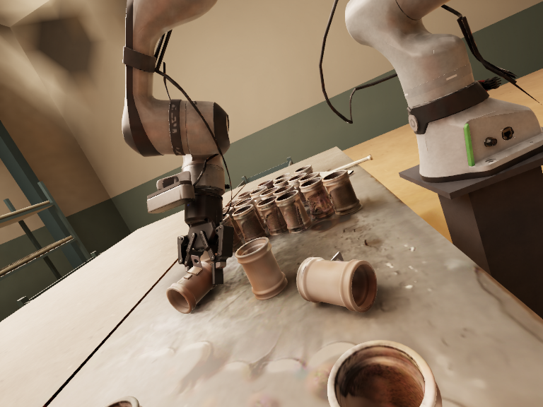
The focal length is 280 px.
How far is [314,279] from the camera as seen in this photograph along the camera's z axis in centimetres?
34.0

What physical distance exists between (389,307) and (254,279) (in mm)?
192

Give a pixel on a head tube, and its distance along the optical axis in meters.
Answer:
(181, 291), 0.474 meters

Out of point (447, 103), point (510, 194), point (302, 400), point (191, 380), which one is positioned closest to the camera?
point (302, 400)

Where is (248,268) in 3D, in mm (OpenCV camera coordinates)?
(-34, 97, 419)

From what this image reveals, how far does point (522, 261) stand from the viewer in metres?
0.56

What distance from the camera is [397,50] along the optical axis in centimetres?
50.7

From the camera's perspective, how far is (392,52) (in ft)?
1.70

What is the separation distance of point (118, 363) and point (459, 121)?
0.68 metres

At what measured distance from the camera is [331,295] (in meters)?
0.32

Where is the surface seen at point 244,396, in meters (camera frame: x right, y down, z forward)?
(-0.027, 0.191, 0.281)

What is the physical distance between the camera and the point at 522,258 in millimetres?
563

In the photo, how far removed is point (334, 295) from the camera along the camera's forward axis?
319 millimetres

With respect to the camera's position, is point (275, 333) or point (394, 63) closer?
point (275, 333)

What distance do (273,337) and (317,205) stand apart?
35.3 cm

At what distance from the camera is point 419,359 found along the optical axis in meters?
0.15

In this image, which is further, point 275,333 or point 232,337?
point 232,337

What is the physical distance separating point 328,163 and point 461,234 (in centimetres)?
67.6
